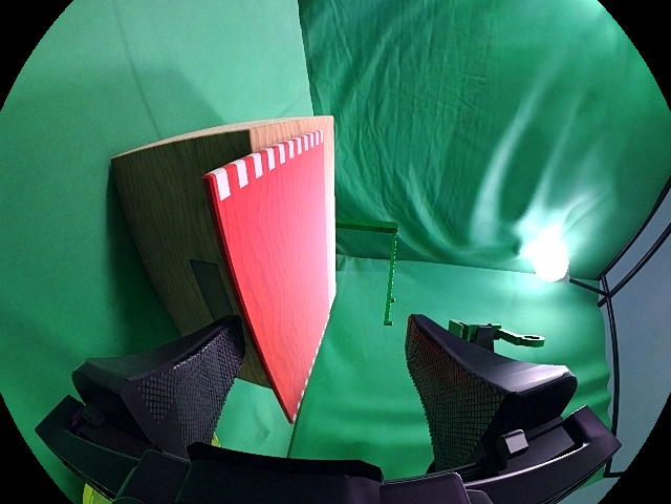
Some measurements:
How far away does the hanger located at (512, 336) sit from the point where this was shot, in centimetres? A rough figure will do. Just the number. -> 23
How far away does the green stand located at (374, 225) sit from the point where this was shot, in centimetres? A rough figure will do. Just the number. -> 41
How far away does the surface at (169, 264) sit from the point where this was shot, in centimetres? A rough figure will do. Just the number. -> 13
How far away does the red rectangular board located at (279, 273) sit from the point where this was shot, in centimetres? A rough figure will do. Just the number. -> 12
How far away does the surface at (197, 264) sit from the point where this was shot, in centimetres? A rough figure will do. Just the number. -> 13
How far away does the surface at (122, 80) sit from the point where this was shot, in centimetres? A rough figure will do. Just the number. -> 9
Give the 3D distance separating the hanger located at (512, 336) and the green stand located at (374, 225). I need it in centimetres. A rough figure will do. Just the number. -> 27
